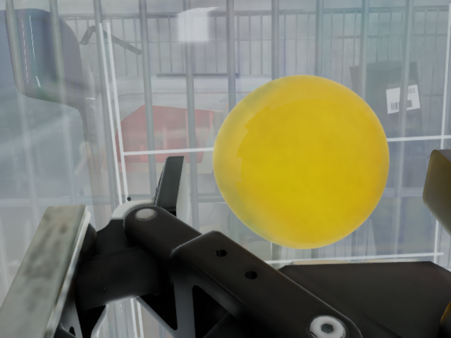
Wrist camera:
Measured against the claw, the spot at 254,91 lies left.
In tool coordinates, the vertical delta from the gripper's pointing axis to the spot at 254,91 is 2.6cm up.
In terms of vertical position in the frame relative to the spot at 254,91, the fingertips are further down.
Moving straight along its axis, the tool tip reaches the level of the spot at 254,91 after 0.6cm.
